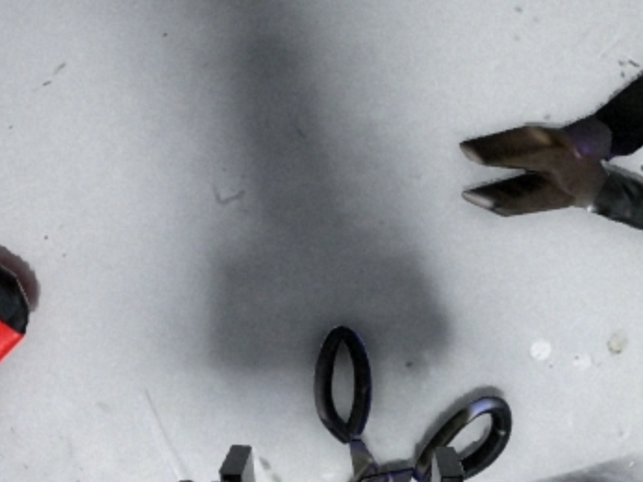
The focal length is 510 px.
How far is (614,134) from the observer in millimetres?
181

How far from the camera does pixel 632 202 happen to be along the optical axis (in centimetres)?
18.0

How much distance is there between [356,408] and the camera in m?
0.209

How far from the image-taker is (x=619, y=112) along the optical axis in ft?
0.596

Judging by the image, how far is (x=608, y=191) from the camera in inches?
7.21

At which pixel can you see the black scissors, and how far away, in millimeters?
[364, 477], 214 millimeters

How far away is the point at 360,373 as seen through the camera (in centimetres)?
20.6

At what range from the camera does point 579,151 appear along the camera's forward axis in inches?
7.22

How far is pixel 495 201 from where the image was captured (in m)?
0.190
